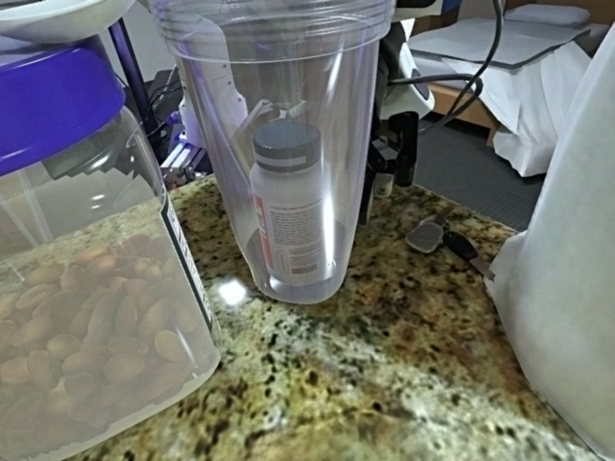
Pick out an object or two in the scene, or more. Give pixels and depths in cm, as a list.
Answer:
- keys [432, 232]: 28.4 cm

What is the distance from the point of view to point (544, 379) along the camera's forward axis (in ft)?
0.60

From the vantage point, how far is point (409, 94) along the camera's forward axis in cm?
34.1

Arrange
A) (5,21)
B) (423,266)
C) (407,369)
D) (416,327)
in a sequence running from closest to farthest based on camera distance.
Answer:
(5,21) < (407,369) < (416,327) < (423,266)

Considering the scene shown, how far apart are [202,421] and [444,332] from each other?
152mm

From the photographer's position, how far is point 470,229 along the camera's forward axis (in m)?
0.29

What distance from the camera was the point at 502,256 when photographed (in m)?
0.26

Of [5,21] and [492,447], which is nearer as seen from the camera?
[5,21]

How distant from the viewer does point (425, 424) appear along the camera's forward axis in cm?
17.9

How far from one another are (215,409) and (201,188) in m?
0.23

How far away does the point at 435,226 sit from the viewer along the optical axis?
0.950 ft

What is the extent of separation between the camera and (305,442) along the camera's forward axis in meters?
0.18

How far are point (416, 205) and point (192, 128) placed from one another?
0.62 meters

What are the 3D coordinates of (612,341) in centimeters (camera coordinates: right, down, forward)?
(12.7, 4.6, 14.4)

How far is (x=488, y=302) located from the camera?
0.23m

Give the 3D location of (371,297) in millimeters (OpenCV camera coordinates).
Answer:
(45, 47, 244)

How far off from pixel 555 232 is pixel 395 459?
0.443 feet
